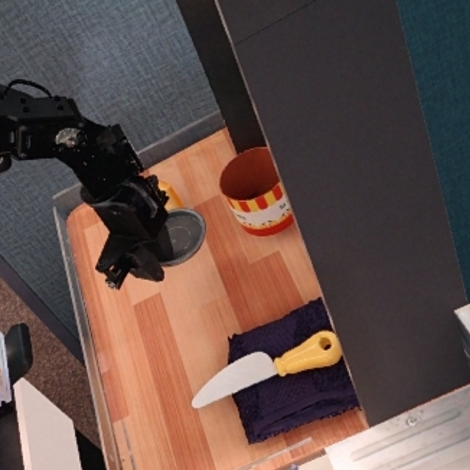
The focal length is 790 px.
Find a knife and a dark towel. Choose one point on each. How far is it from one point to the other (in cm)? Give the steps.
Knife: at (216, 388), depth ~ 64.7 cm
Dark towel: at (273, 407), depth ~ 62.1 cm
Gap in the image plane ~ 4.4 cm
Depth gap = 64.7 - 62.1 = 2.6 cm
Straight-line distance = sqrt(gap in the image plane**2 + depth gap**2) = sqrt(4.4**2 + 2.6**2) = 5.1 cm
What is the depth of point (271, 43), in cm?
33.4
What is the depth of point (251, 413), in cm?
62.5
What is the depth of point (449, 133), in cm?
96.5
